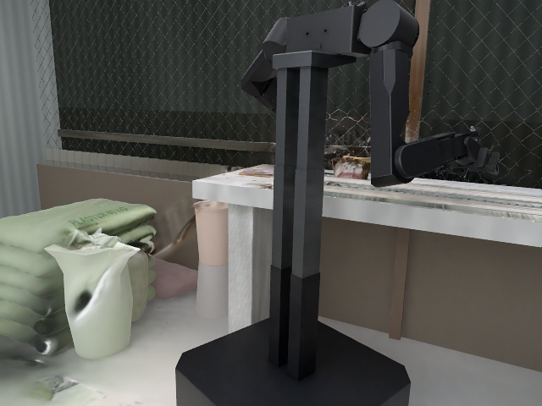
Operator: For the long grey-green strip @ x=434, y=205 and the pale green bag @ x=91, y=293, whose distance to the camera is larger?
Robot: pale green bag
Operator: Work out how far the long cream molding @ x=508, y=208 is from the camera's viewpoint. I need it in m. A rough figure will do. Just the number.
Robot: 1.2
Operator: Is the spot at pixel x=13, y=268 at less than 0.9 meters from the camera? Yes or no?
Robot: no
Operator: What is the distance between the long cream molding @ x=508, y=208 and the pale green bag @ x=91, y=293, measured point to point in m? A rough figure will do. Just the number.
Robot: 1.6
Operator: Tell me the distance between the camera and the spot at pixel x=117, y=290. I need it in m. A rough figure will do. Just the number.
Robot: 1.8
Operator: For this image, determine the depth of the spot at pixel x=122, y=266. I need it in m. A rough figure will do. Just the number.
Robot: 1.8
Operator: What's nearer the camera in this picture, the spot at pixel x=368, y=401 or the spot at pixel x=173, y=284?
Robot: spot at pixel x=368, y=401
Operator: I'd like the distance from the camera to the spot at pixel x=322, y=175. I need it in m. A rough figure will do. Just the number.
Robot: 1.2
